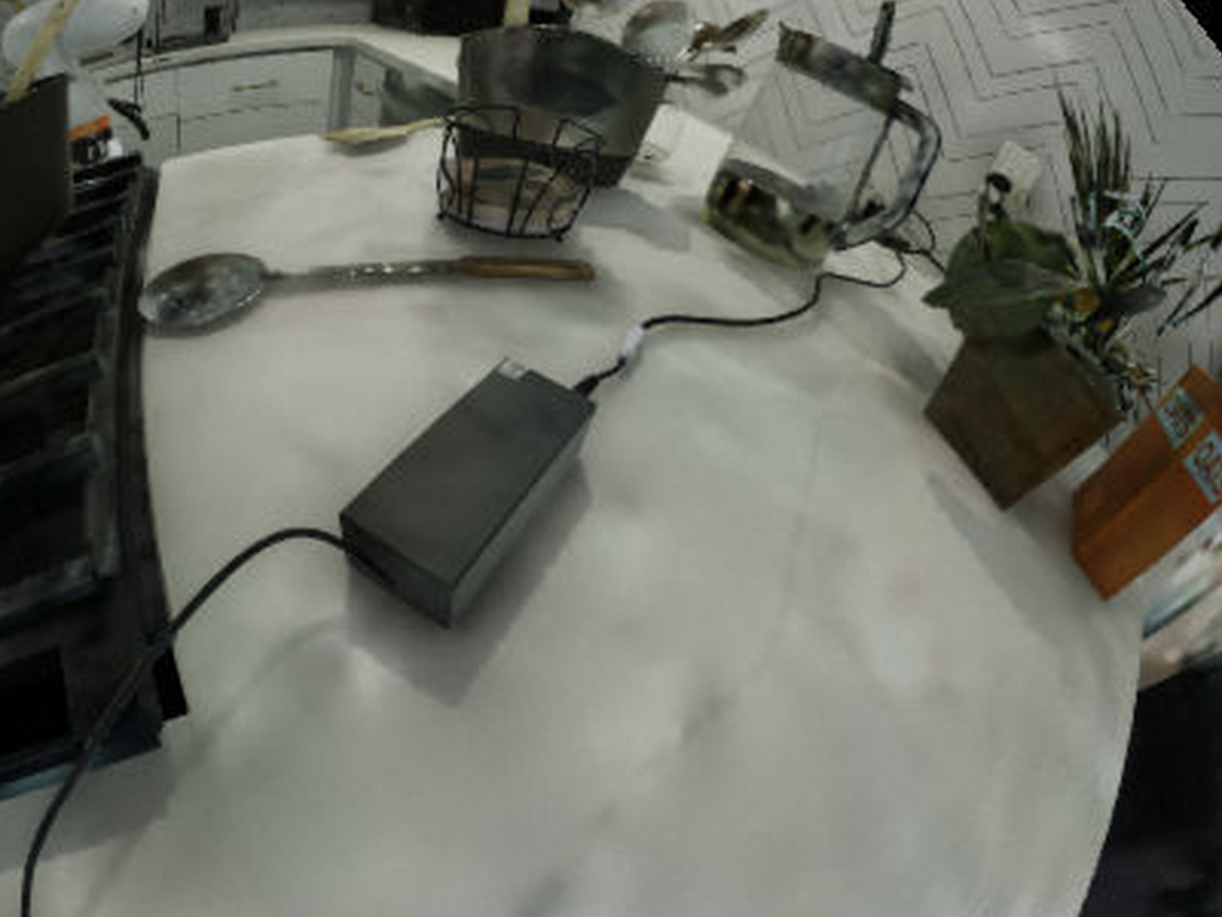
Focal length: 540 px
(1) I'm curious how wide the black power adapter at (450, 469) is. (Unit: centimeters) A rough figure will do.
Solution: 5 cm
(2) Could you estimate how far the glass kettle at (792, 163) is from the camera? (Unit: centimeters) A rough figure will do.
Solution: 42 cm
(3) Between the pan at (38, 209) and the orange carton at (1162, 511), which is at greater depth?
Solution: the orange carton
(4) Which is farther away in this picture, the potted plant at (1018, 346) or the black power adapter at (450, 469)?
Solution: the potted plant
